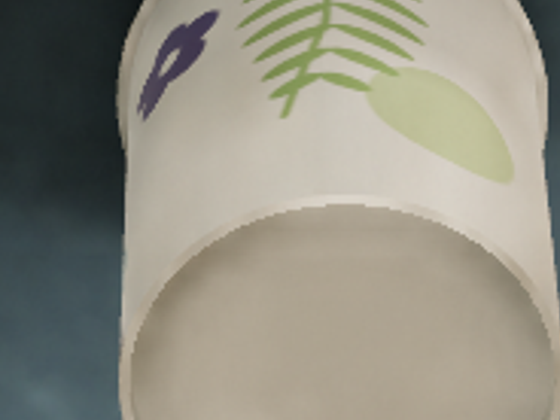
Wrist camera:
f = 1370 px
### What's nearer the camera in this picture, the spot at (53, 409) or the spot at (518, 175)? Tell me briefly.
The spot at (518, 175) is the nearer one.

### How far is the white paper cup located at (257, 266) away from the spot at (442, 47)? In mm, please. Tell me briefly.
About 48 millimetres, straight-line.

### Please compare the white paper cup located at (257, 266) and the spot at (442, 47) and say which is nearer to the camera. Tell me briefly.
Closer: the white paper cup located at (257, 266)

### Along the viewing direction, how far away is the spot at (512, 28)? In mm, please. Tell me briefly.
The camera is 220 millimetres from the spot at (512, 28).

### distance camera the spot at (327, 108)
In mm, please. Tell me briefly.
It's about 163 millimetres away.

### Report the depth value at the spot at (546, 391). In mm, please. Tell me briefly.
It's roughly 162 millimetres from the lens.

### How far is it from the spot at (53, 409) over to the spot at (518, 175)? In mm, please. Tell me briefly.
About 125 millimetres, straight-line.

